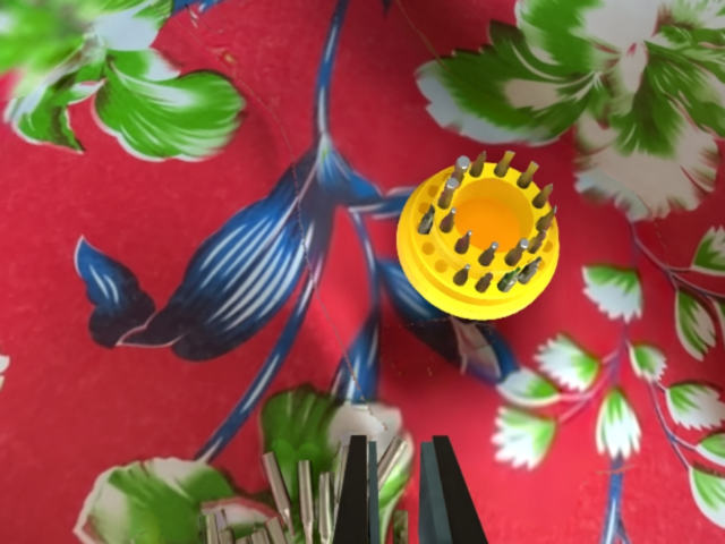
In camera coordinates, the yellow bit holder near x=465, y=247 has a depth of 197mm.
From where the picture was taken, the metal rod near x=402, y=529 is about 190mm away.
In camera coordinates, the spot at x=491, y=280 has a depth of 208mm.
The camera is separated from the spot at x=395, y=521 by 191mm.
